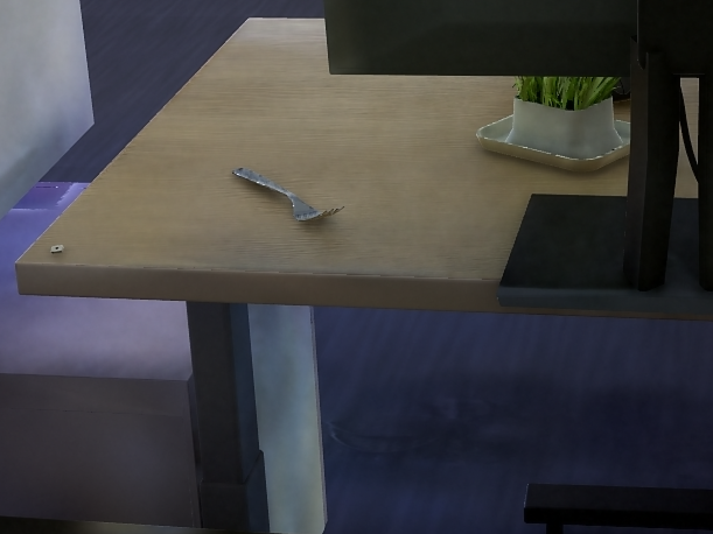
the silver fork located at (300, 211) further than 400 cm from cam
Answer yes or no. No.
Let me know the depth of point (567, 81). 167 cm from the camera.
Could you estimate how much farther point (486, 482) is from the camera than point (693, 76)? About 124 cm further away.
Need the closer of point (711, 85) and point (505, 461) to the camera. I'd say point (711, 85).
